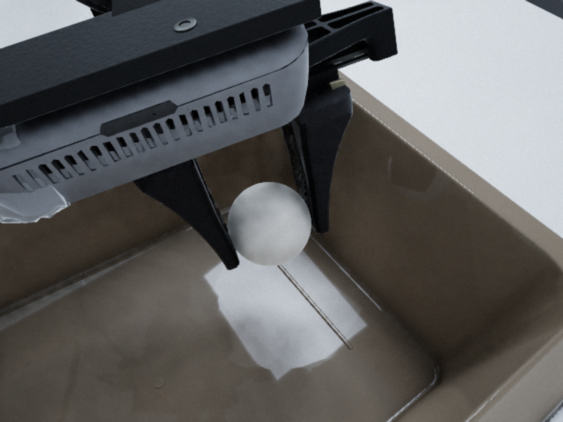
- Given the spot at column 334, row 404 and the spot at column 250, row 84, return the one closer to the camera. Tell me briefly.
- The spot at column 250, row 84 is the nearer one.
- Distance of the spot at column 148, row 389 from the lens, in cm? No need to be exact. Tell me briefly.
- The spot at column 148, row 389 sits about 24cm away.
- Depth order question: does the spot at column 339, row 159 come after the spot at column 107, row 66 going away from the camera?
- yes
- I want to know how far the spot at column 250, row 84 is from the spot at column 339, row 159. Use cm. No need to be exact. Tell me briefly.
- Somewhere around 17cm.
- Tell me by how much the spot at column 355, row 3 is farther from the camera than the spot at column 410, row 391. Use cm. No need to be exact. Tell me briefly.
- Estimated 30cm.
- What is the true 3D distance from the spot at column 334, row 404 to the spot at column 148, row 389, in cm? No need to be exact. Tell me briefly.
- Somewhere around 9cm.
- I need the actual distance from the spot at column 410, row 391 to the spot at column 355, row 3, not the on-screen one. Use cm. No need to be exact. Tell me briefly.
- ~44cm
